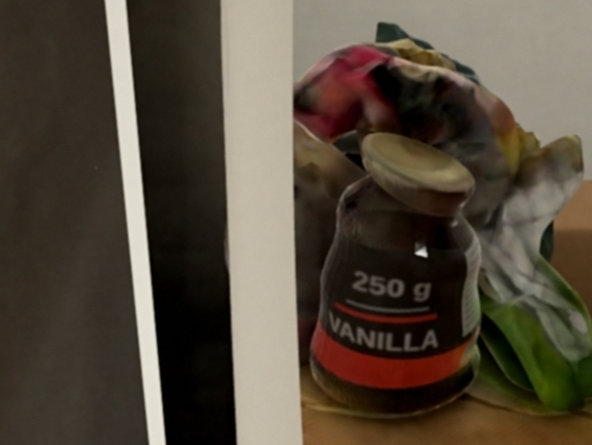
Hey, which is nearer the camera, point (583, 49) or the dark jar at (413, 275)?
The closer one is the dark jar at (413, 275).
Hey, which is nearer the camera, point (378, 227) or point (413, 40)?
The closer one is point (378, 227).
Hey, which is nearer the camera, point (300, 275) or point (366, 209)?
The closer one is point (366, 209).
